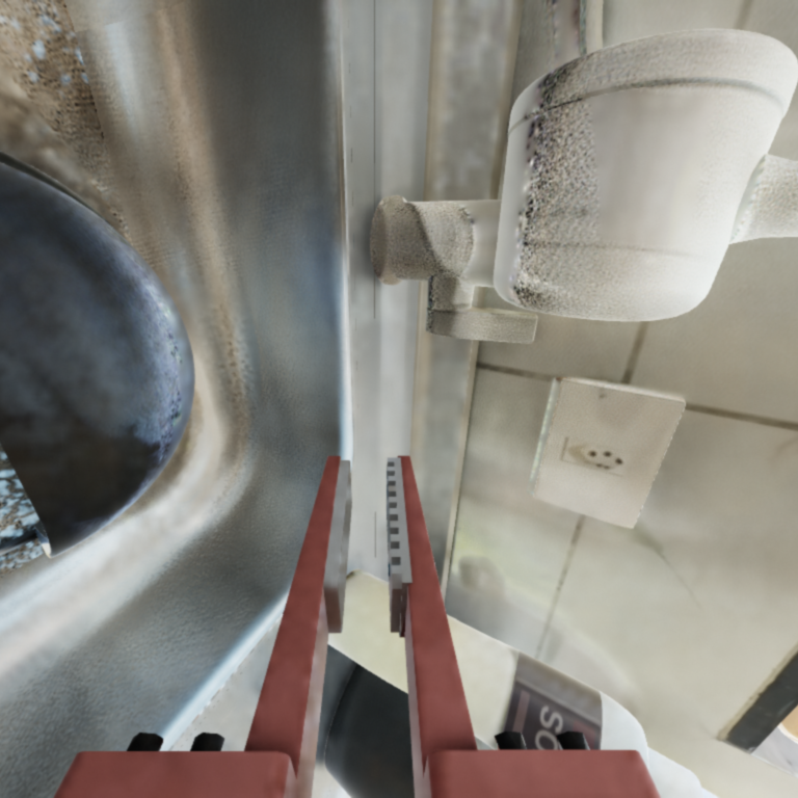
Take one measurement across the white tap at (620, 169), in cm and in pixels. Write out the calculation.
Physical size ≈ 10.3 cm
Opposite edges: (576, 58), (678, 314)
Apparent size = sqrt((678 - 576)^2 + (314 - 58)^2) = 276 px
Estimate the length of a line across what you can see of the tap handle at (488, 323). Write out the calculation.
Physical size ≈ 6.6 cm
Opposite edges: (426, 319), (536, 327)
Apparent size = sqrt((536 - 426)^2 + (327 - 319)^2) = 110 px
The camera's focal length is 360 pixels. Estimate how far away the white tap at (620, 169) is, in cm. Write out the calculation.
Depth = focal length * physical size / apparent size = 360 * 10.3 / 276 = 13.4 cm
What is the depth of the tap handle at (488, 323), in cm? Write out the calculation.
Depth = focal length * physical size / apparent size = 360 * 6.6 / 110 = 21.6 cm
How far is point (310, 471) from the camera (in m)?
0.283
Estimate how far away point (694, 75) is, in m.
0.117
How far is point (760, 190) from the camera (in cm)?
13.2
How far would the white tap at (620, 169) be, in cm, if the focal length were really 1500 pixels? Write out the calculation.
Depth = focal length * physical size / apparent size = 1500 * 10.3 / 276 = 56.0 cm
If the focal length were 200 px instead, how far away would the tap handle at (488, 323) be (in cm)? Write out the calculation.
Depth = focal length * physical size / apparent size = 200 * 6.6 / 110 = 12.0 cm
